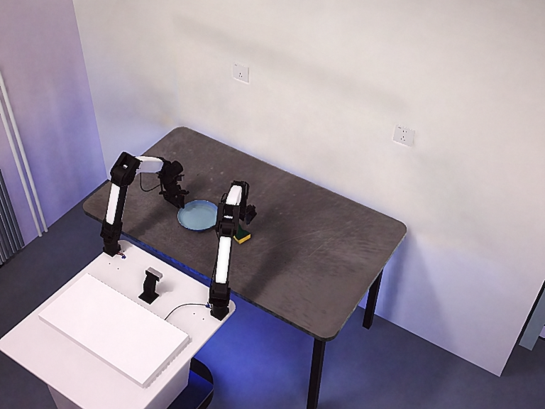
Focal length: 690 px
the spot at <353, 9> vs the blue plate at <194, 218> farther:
The blue plate at <194, 218>.
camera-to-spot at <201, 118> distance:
3.63 meters.
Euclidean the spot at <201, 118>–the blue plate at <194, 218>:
0.64 meters.
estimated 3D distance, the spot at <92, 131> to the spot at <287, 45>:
1.68 meters.
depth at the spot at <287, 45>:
3.01 meters.
